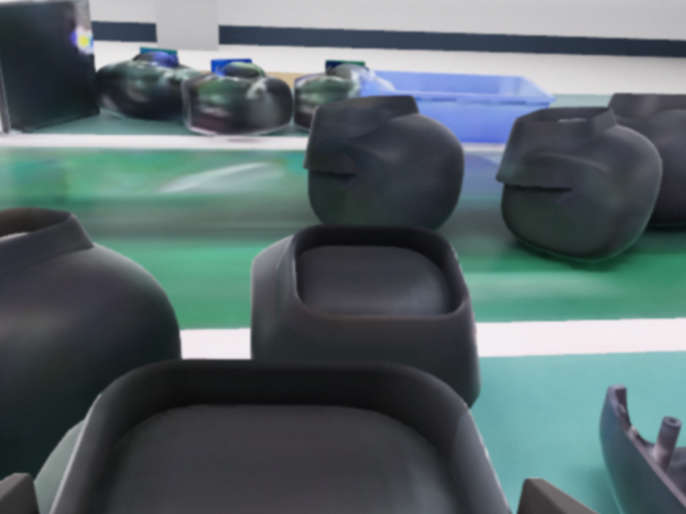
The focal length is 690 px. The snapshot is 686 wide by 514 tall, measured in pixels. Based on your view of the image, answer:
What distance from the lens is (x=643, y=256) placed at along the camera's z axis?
0.60 m

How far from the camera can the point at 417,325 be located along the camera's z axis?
0.889 ft

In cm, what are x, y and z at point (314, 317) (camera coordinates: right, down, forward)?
(-1.2, 2.5, 26.7)

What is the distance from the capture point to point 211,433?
13.4cm

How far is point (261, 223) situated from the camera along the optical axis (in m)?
0.61

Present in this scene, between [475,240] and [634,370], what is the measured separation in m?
0.20

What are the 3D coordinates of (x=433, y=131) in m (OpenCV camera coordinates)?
(0.069, -0.096, 0.550)

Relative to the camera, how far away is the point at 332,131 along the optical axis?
1.810 ft

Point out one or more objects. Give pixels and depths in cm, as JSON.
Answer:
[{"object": "dark rounded housing", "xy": [552, 203], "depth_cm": 55.7}]

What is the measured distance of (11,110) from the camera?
0.76 meters

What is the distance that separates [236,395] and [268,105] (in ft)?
2.28

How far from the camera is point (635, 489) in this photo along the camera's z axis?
0.911ft

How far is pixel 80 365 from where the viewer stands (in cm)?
26.3
